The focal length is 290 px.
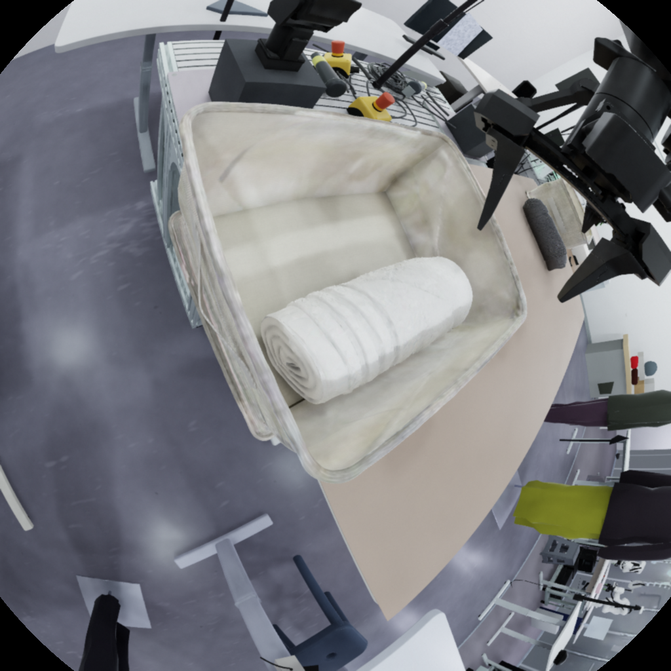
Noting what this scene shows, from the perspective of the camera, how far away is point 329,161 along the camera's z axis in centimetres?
26.1

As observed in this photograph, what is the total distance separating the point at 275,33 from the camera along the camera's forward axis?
0.817 ft

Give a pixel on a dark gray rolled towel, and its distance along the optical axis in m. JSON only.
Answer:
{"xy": [550, 254], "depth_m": 0.636}

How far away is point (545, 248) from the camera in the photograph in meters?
0.64

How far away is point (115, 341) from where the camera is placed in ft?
2.85

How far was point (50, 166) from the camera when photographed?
71.1cm

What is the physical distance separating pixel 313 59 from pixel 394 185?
51.9 centimetres

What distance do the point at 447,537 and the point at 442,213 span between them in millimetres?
451

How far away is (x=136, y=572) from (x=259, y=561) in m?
0.55

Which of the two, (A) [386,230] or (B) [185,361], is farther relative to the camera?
(B) [185,361]

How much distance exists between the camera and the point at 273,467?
110.8 centimetres

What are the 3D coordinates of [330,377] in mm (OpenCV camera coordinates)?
(-3, 28, 190)

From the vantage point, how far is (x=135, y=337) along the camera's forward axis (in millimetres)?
911

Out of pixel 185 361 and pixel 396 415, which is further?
pixel 185 361

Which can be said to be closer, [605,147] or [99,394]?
[605,147]

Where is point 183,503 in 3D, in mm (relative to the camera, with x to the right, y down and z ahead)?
(-586, 650, 898)

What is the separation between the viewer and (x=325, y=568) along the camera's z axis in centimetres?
113.0

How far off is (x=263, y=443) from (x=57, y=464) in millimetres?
868

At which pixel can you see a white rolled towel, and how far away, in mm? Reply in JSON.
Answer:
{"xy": [318, 330], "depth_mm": 191}
